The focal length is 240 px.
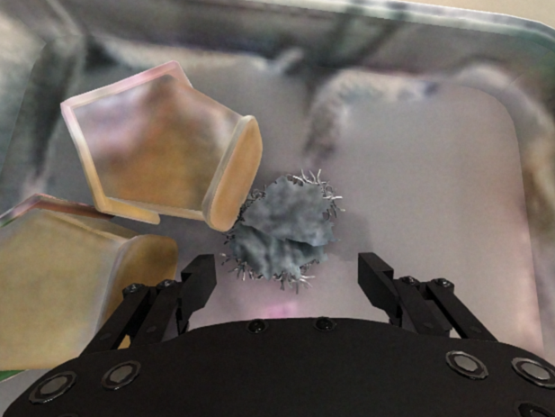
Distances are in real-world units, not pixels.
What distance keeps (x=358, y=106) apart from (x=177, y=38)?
0.119m

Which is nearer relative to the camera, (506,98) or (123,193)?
(123,193)

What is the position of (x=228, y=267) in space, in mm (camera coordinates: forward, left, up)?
(133, 27, -32)

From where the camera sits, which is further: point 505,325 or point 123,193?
point 505,325

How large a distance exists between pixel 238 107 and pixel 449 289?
0.139 meters

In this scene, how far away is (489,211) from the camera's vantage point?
136 mm

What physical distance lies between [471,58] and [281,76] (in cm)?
10.8

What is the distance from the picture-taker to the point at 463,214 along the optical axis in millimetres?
136

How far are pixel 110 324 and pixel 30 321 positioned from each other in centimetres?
5.3

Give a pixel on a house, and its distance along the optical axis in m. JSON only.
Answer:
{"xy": [169, 163], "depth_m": 0.099}

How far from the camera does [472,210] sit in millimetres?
136

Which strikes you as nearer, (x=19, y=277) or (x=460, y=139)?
(x=19, y=277)

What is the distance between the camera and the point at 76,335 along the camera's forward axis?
0.088 meters

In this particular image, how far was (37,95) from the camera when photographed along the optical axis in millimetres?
153

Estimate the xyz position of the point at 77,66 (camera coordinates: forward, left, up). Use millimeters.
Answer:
(157, 127, 91)

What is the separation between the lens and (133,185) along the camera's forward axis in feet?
0.323

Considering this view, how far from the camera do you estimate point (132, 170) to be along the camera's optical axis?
0.327ft

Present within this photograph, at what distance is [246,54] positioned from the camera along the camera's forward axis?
0.502 ft
